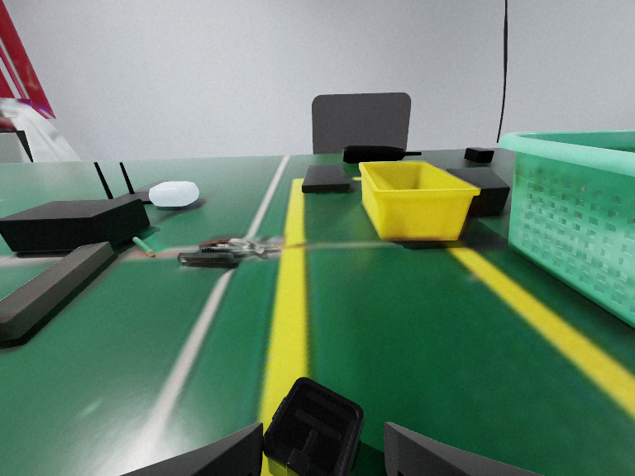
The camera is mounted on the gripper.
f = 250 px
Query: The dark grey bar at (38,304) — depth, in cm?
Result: 17.3 centimeters.
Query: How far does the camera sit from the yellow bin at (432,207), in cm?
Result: 24.8 centimeters.
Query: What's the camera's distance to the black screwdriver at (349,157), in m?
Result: 0.609 meters.
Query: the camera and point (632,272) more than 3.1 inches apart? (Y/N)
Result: Y.
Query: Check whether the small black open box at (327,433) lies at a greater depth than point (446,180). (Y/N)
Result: N.
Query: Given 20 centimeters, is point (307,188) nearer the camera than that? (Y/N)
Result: N.
